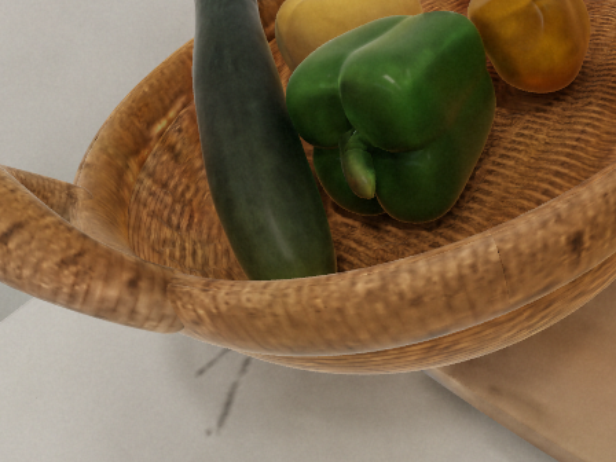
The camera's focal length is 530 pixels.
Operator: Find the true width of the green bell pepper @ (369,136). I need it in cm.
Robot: 8
